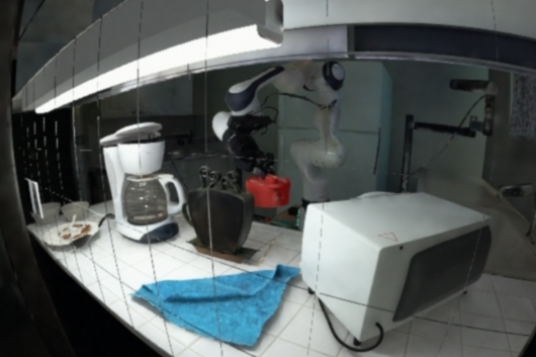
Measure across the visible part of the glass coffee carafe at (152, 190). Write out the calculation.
Physical span ≈ 15.0 cm
Opposite edges: (151, 173), (156, 221)
Apparent span = √((156 - 151)² + (221 - 173)²) = 48 px
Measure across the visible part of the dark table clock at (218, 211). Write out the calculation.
Physical span ≈ 23.7 cm
Opposite edges: (215, 170), (223, 259)
Apparent span = √((223 - 215)² + (259 - 170)²) = 89 px
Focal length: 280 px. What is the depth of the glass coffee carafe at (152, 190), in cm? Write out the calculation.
Depth = focal length × physical span / apparent span = 280 × 15.0 / 48 = 87.5 cm
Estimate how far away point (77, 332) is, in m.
0.820
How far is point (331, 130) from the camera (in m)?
1.071
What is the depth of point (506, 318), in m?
0.429
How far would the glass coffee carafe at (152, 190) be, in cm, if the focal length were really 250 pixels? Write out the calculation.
Depth = focal length × physical span / apparent span = 250 × 15.0 / 48 = 78.1 cm
